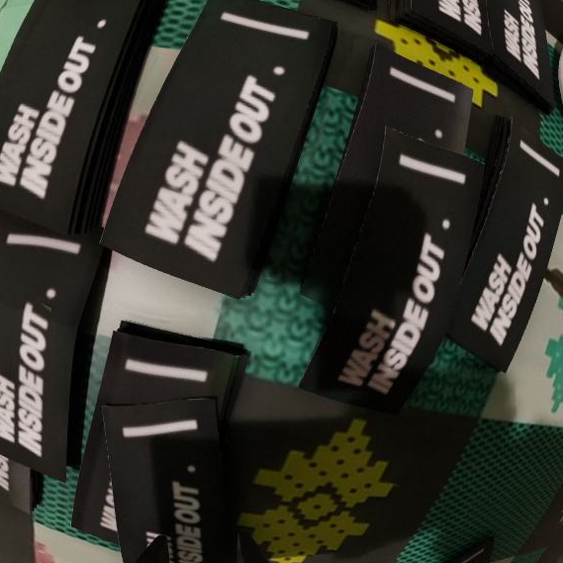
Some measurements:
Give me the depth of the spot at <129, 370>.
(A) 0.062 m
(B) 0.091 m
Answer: (B)
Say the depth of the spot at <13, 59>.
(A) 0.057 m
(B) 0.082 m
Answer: (B)
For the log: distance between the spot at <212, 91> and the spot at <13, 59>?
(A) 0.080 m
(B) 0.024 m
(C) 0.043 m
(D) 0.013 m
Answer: (A)
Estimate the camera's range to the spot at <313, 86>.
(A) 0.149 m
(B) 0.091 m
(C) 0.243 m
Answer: (B)
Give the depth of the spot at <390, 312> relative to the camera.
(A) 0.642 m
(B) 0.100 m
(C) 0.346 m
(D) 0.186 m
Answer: (B)
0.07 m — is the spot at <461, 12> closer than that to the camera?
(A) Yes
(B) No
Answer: (B)
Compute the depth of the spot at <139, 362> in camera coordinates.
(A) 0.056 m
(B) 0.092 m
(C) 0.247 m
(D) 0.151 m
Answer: (B)
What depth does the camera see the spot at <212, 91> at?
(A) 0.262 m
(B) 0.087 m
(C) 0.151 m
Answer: (B)
